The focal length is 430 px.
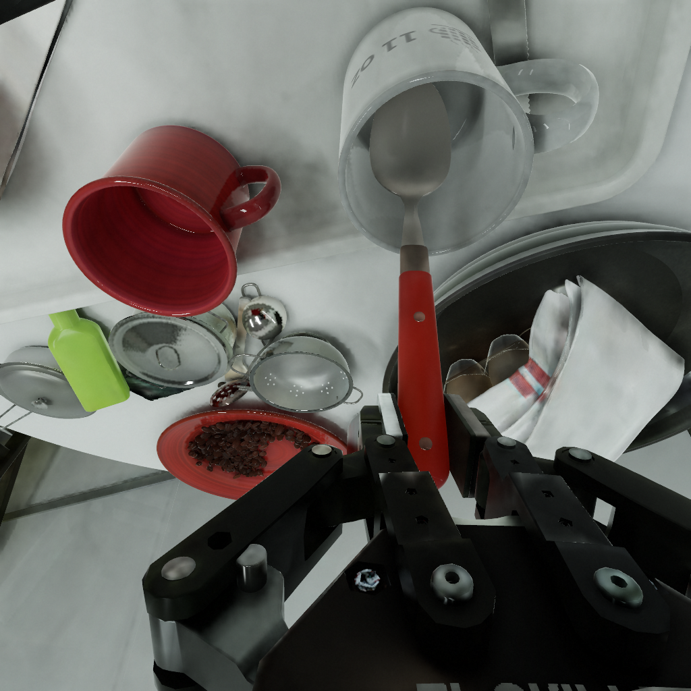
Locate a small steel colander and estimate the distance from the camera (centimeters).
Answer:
(316,364), 43.1 centimeters

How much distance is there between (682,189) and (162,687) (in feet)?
1.240

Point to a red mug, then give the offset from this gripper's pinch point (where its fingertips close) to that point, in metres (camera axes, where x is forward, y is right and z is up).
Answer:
(172,196), offset (0.041, -0.111, 0.101)

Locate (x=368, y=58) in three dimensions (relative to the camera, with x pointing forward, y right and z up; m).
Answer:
(0.197, 0.011, 0.131)

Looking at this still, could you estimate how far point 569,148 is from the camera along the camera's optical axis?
268mm

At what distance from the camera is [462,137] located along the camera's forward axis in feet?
0.836

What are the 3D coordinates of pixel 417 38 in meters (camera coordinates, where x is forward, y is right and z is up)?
(0.182, 0.030, 0.130)

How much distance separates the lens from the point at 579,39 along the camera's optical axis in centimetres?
22.6

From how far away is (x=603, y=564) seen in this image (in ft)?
0.231

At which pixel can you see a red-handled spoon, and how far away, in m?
[405,117], 0.212 m

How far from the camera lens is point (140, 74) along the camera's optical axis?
0.794ft

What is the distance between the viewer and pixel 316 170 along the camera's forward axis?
0.926ft

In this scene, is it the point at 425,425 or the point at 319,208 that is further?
the point at 319,208

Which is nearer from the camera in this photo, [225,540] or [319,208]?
[225,540]

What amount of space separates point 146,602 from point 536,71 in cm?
26.5

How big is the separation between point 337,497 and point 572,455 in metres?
0.065

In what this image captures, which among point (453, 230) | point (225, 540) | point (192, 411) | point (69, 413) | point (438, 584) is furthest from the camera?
point (192, 411)

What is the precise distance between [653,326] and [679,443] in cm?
30.3

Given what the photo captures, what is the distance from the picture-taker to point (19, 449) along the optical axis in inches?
46.91

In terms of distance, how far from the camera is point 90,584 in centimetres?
95.9
